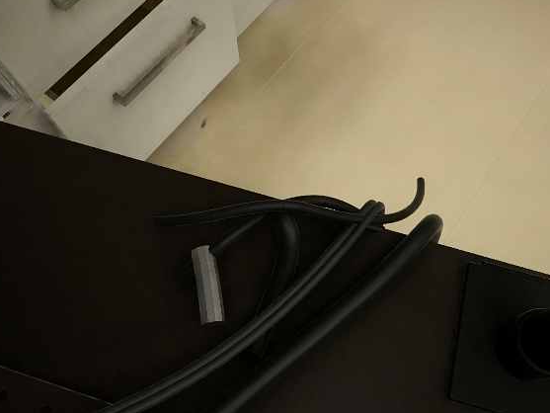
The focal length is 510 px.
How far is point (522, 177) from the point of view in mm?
1273

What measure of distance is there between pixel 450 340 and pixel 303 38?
126.9cm

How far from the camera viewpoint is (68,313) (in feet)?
0.993

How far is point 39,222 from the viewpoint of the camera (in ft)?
1.064

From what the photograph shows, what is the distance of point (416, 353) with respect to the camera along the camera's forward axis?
0.291 metres

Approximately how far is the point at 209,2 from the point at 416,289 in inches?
35.20

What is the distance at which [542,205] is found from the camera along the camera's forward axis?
124.6 centimetres

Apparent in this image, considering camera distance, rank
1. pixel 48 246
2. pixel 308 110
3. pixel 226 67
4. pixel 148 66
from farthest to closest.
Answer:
pixel 308 110 → pixel 226 67 → pixel 148 66 → pixel 48 246

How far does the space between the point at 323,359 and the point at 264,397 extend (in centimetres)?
3.9

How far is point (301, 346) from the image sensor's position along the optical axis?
27.2 centimetres

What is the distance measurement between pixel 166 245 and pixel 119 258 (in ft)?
0.094

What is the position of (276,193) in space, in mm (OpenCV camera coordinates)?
(5, -33, 1268)

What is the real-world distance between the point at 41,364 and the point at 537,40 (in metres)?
1.535

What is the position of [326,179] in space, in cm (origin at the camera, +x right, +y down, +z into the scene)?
(12.9, -6.8, 127.9)

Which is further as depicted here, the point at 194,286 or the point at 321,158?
the point at 321,158

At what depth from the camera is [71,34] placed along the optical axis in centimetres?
84.8

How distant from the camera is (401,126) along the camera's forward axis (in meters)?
1.329

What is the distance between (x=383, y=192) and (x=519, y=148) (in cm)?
38.1

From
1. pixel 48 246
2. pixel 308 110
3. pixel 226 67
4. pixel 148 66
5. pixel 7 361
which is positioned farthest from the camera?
pixel 308 110

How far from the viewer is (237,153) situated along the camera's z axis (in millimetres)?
1309

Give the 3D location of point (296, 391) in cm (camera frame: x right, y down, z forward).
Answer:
(1.2, 10.2, 28.5)

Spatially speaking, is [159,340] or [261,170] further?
[261,170]

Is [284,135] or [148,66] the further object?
[284,135]
